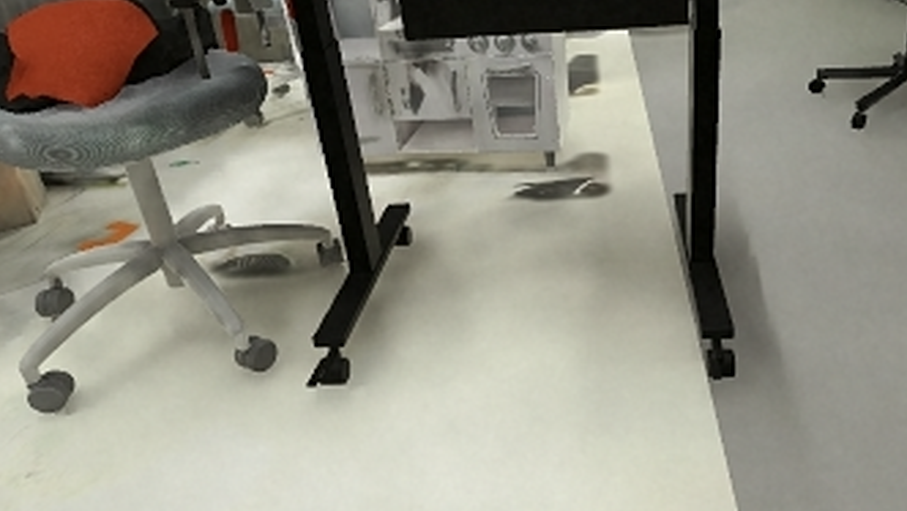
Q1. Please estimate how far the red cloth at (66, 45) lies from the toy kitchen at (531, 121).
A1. It's about 115 cm.

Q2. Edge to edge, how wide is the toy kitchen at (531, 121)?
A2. About 25 cm.

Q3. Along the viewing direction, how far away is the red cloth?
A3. Estimated at 126 cm.

